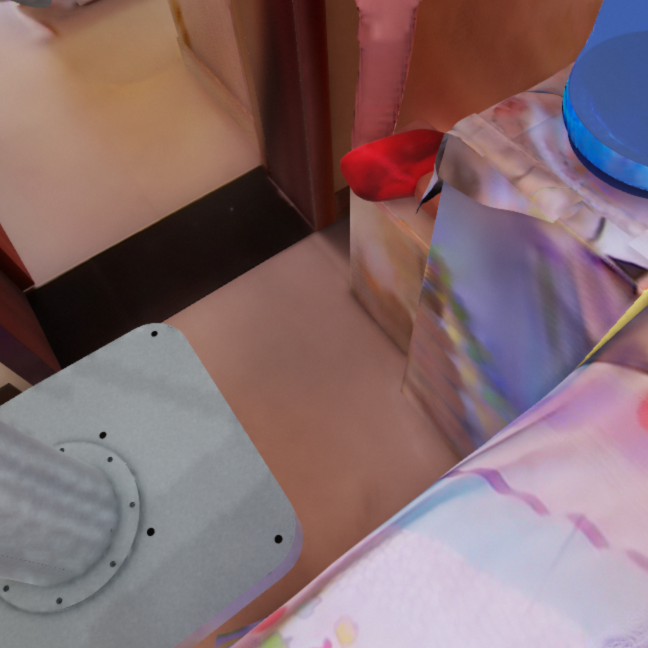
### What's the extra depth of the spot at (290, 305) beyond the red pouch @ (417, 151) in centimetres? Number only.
47.3

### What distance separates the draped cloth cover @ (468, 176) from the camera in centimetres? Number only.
62.3

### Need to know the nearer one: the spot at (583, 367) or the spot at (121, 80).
spot at (583, 367)

